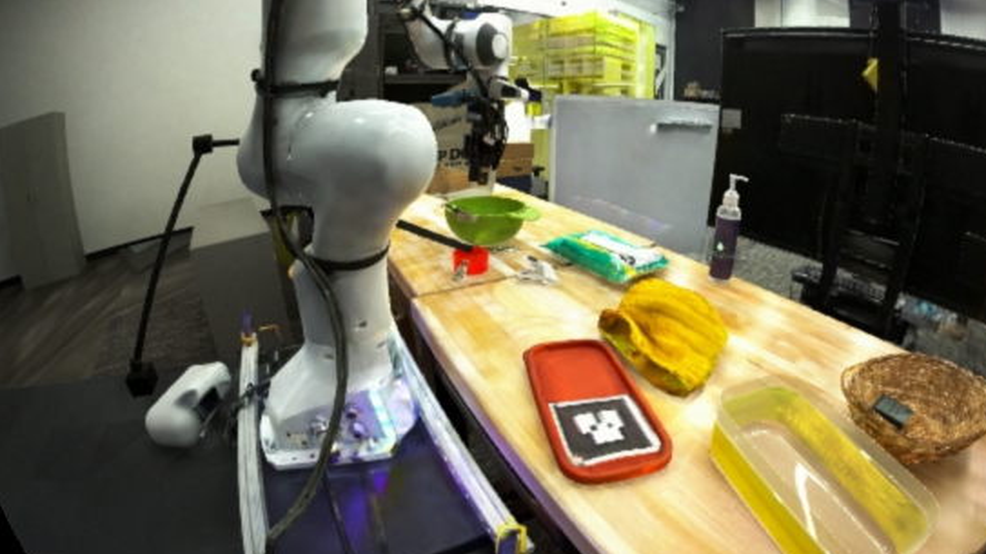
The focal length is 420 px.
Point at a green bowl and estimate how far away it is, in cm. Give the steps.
Location: (483, 218)
Edge pixels: (446, 221), (533, 221)
Size in pixels = 533 − 446 = 87 px
Physical size ≈ 19.1 cm
Distance from the camera = focal length × physical size ÷ size in pixels = 420 × 19.1 ÷ 87 = 92.2 cm
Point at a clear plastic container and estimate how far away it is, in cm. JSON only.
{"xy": [801, 474], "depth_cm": 31.4}
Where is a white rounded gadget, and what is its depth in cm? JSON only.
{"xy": [171, 427], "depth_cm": 36.3}
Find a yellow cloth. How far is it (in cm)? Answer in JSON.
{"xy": [660, 327], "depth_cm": 53.6}
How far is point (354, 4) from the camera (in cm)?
31.8
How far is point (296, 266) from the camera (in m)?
0.383
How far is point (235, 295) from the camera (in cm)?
169.4
